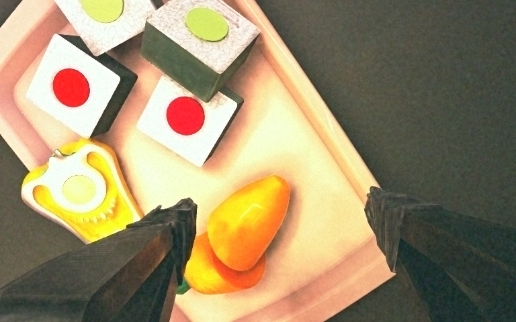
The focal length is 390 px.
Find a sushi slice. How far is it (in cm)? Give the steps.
Position in the image: (203, 31)
Edges: (156, 10), (238, 69)
Span in the image = sqrt((238 - 156)^2 + (69 - 10)^2) = 101 px
Actual span ≈ 4.2 cm
Distance from the camera = focal length * actual span / span in the image = 390 * 4.2 / 101 = 16.2 cm
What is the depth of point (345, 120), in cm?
19.7
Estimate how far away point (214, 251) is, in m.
0.184
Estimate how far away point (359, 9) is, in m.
0.183
